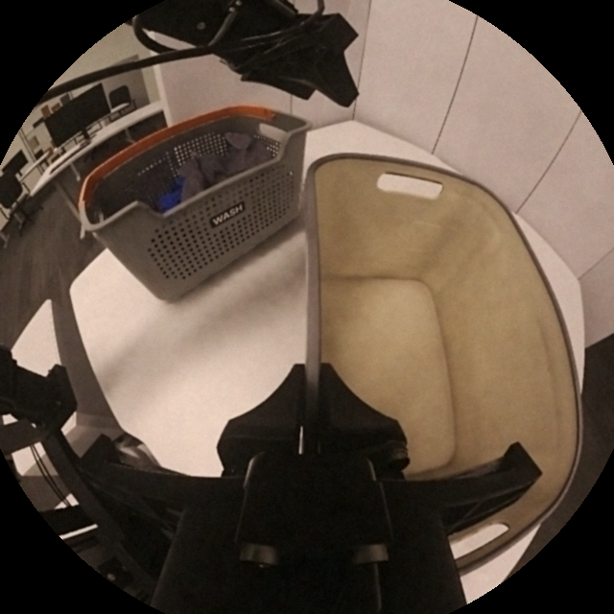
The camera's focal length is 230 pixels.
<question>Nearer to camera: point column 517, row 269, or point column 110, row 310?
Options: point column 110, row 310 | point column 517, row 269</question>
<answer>point column 517, row 269</answer>
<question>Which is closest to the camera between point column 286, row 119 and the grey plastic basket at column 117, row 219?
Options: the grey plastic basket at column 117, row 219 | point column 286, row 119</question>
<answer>the grey plastic basket at column 117, row 219</answer>
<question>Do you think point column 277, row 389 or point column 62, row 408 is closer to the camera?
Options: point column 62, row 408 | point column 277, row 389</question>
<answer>point column 277, row 389</answer>
